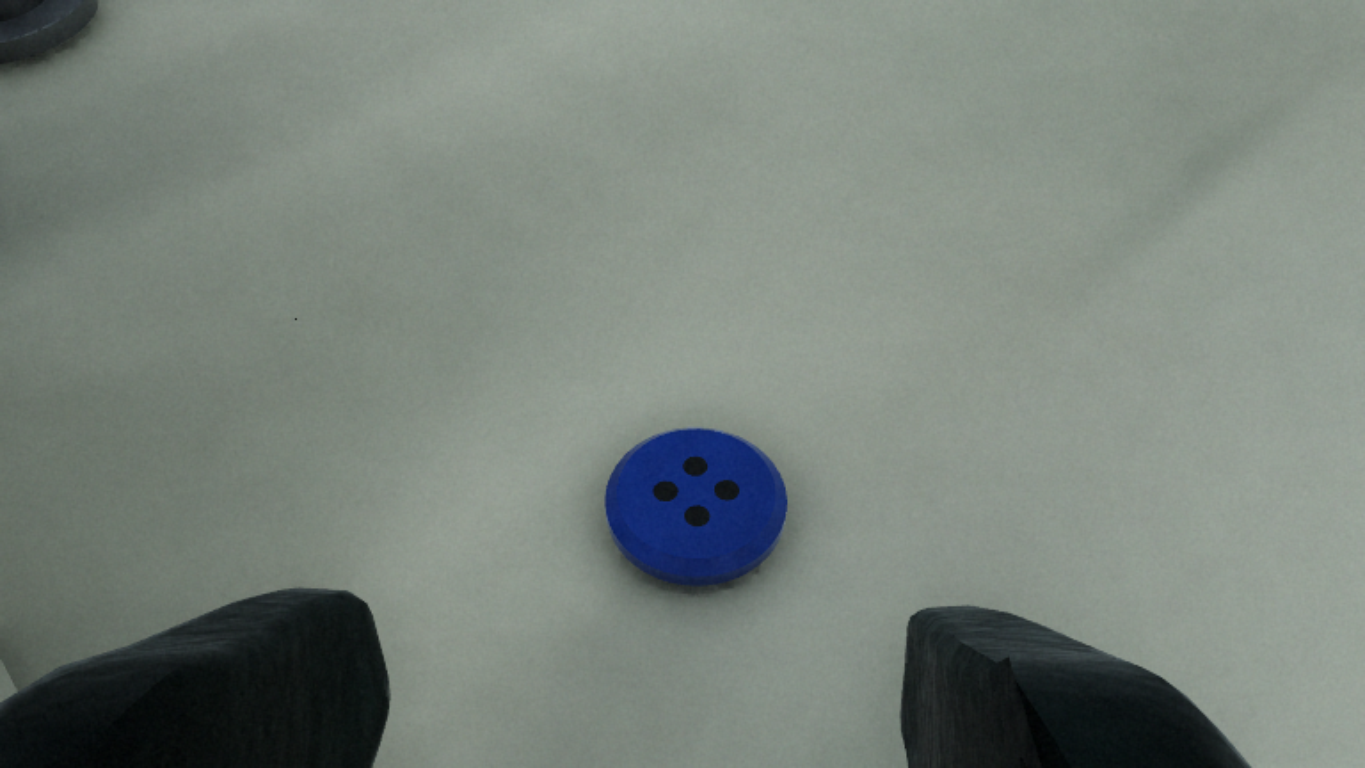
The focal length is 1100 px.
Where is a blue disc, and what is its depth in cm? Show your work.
Location: (692, 488)
Opposite edges: (604, 506), (787, 506)
Size in the image = 787 - 604 = 183 px
True size: about 2.2 cm
Depth = focal length * true size / size in the image = 1100 * 2.2 / 183 = 13.2 cm
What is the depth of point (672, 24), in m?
0.211
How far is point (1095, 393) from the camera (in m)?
0.150
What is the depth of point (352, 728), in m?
0.072
